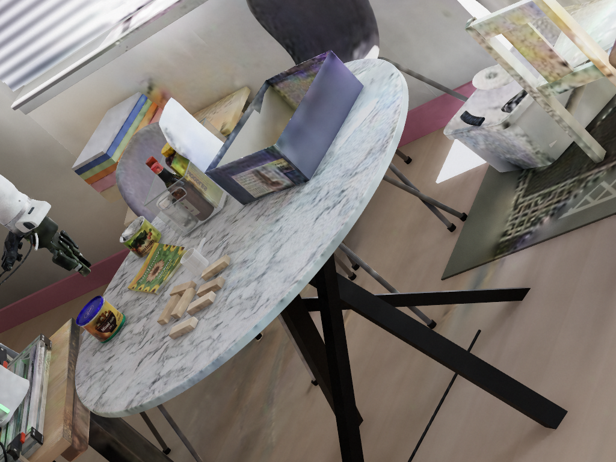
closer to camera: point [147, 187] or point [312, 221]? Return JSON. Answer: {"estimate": "point [312, 221]"}
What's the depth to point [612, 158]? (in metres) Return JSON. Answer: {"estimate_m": 4.61}
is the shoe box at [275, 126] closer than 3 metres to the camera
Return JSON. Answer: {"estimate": false}
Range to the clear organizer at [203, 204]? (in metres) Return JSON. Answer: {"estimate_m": 4.19}
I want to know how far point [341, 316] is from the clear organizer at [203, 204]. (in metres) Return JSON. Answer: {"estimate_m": 0.43}
